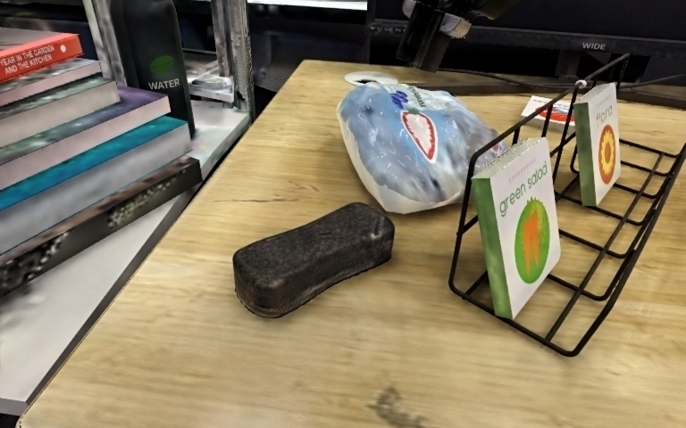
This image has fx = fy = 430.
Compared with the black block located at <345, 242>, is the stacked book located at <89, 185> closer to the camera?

no

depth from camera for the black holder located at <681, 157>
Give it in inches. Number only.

16.2

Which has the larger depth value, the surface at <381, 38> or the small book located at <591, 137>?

surface at <381, 38>

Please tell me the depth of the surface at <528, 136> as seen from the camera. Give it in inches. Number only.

22.4

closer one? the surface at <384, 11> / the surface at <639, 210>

surface at <639, 210>

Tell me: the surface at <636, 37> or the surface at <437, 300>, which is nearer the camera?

surface at <437, 300>

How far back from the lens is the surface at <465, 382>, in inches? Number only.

10.1

